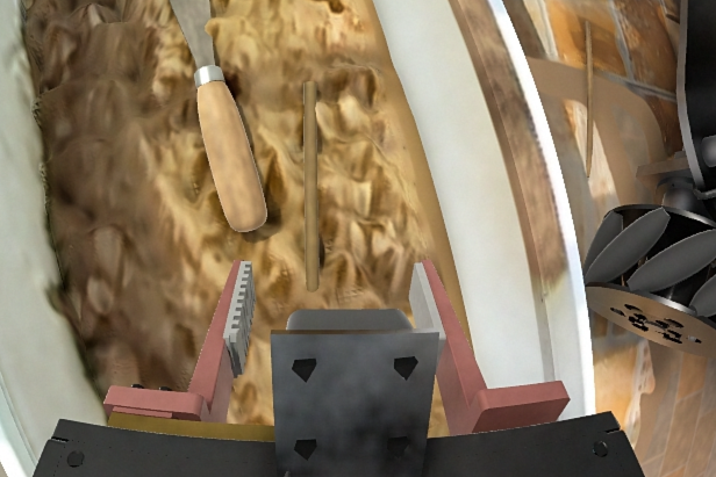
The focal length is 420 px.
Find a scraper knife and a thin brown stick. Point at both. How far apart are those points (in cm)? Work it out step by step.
Scraper knife: pixel (243, 201), depth ≈ 19.0 cm
Thin brown stick: pixel (308, 116), depth ≈ 20.6 cm
Gap in the image plane ≈ 5.4 cm
Depth gap = 20.6 − 19.0 = 1.6 cm
Distance = √(gap in the image plane² + depth gap²) = √(5.4² + 1.6²) = 5.6 cm
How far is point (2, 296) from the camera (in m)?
0.137
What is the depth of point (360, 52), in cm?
21.9
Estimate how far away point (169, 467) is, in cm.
7.6
